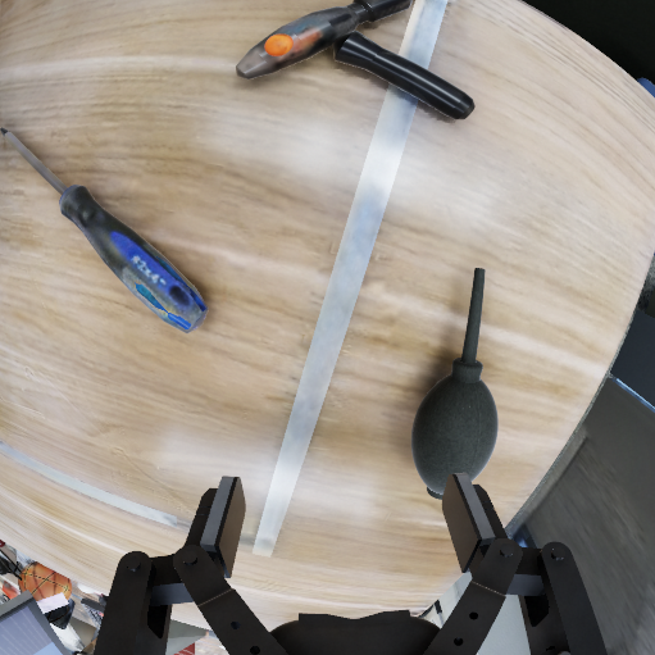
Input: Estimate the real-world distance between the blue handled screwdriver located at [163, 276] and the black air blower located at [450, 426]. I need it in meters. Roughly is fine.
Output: ~0.17m.
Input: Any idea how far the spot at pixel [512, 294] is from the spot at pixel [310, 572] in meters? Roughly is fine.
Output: ~0.31m.
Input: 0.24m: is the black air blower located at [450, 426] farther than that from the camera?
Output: No.
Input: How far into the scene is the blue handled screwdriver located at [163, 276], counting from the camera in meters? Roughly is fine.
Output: ~0.18m.
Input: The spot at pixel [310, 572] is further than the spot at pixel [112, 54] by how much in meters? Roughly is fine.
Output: ~0.15m.
